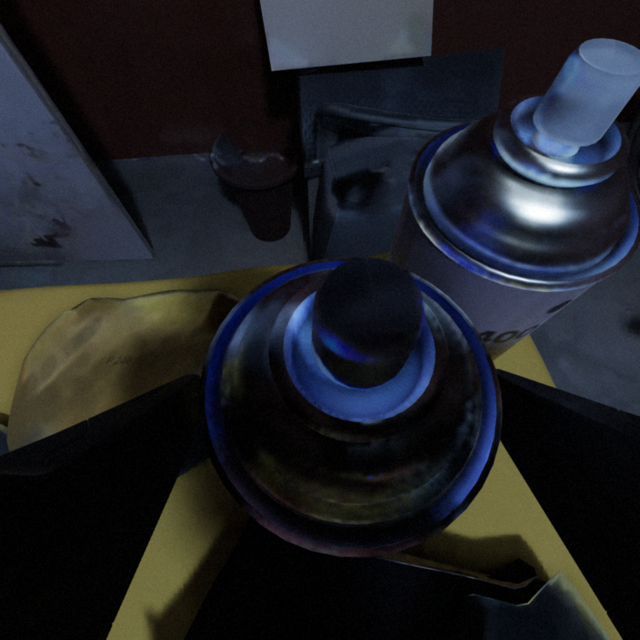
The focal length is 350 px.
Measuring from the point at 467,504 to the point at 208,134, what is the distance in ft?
4.288

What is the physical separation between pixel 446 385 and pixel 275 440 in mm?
33

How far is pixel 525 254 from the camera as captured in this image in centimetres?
9.3

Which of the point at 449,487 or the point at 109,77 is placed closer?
the point at 449,487

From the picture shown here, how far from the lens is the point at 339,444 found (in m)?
0.061

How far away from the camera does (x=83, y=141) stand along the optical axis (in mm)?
1113

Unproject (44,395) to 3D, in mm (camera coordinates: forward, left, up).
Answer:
(224, 176, -48)

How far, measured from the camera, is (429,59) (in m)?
0.881

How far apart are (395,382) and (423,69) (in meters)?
1.049

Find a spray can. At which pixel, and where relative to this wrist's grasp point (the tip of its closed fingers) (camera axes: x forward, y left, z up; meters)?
[372,372], offset (-0.058, 0.000, 0.014)

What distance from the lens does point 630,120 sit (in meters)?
1.272

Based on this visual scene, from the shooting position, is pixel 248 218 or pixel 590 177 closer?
pixel 590 177

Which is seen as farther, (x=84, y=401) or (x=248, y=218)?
(x=248, y=218)

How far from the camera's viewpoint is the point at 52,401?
0.727 feet

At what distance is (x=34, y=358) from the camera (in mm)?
240

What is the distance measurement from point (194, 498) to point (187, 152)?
4.087 feet

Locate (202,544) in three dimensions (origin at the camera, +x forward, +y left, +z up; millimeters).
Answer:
(199, 67, -128)

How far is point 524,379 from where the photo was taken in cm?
9.5
